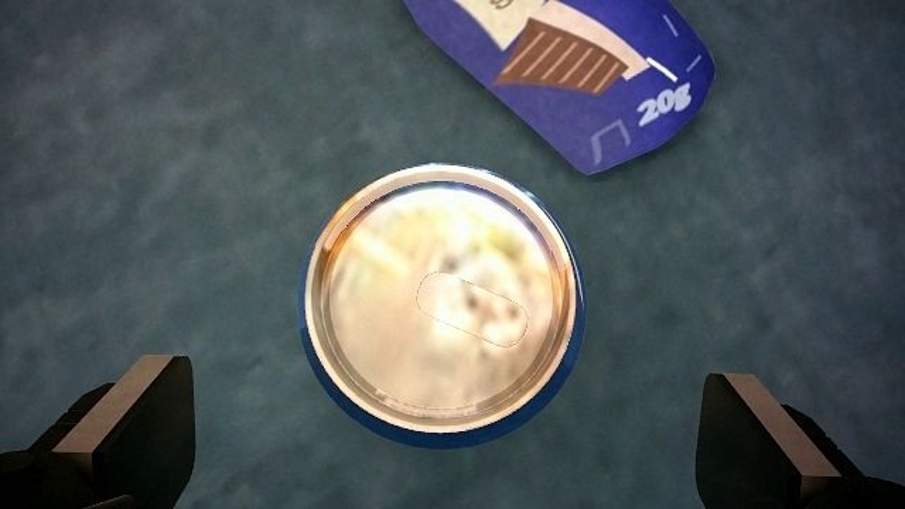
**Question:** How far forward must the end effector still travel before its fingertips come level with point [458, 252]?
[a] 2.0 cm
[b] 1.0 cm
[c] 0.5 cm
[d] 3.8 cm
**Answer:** [d]

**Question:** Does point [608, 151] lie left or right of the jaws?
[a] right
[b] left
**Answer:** [a]

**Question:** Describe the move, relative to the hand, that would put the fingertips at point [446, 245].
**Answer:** 0.1 cm to the left / 1.9 cm up / 3.8 cm forward

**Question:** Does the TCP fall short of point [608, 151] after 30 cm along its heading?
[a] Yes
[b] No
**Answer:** [b]

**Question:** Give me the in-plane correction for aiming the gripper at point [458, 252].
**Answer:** 0.2 cm to the right / 1.8 cm up

